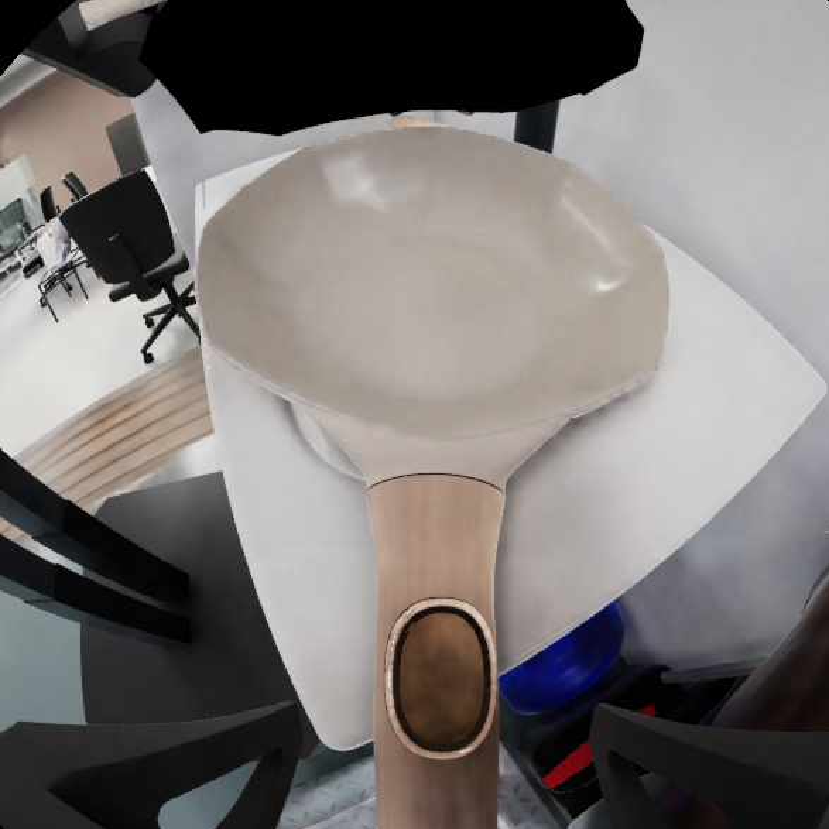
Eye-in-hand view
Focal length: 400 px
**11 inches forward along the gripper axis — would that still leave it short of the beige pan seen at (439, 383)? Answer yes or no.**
No

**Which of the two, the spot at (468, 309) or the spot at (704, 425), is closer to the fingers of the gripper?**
The spot at (704, 425) — that one's closer.

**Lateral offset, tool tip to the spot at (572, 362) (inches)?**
It's 3.4 inches right.

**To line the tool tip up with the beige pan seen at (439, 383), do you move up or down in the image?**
Camera frame says up.

